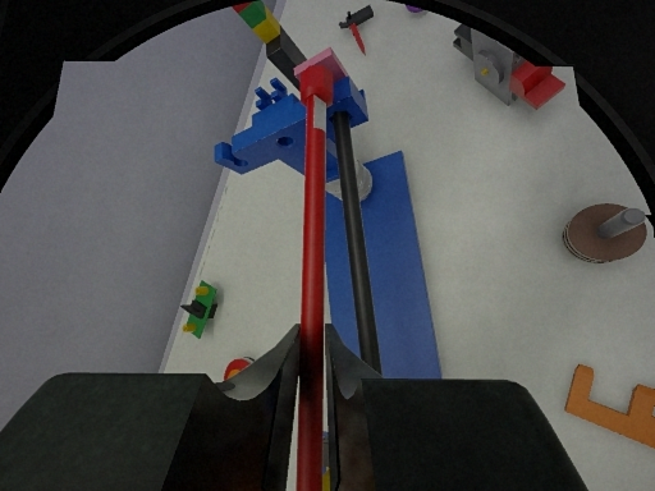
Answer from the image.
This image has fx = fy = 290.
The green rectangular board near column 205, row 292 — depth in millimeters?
451
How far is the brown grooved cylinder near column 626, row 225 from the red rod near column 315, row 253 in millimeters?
203
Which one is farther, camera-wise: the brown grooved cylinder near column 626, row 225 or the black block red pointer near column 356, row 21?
black block red pointer
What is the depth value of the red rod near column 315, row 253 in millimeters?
147
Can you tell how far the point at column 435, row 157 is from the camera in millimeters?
332
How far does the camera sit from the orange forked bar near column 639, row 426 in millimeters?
219
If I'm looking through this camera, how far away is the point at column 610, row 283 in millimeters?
243
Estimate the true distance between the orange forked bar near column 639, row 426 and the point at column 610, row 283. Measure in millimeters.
110
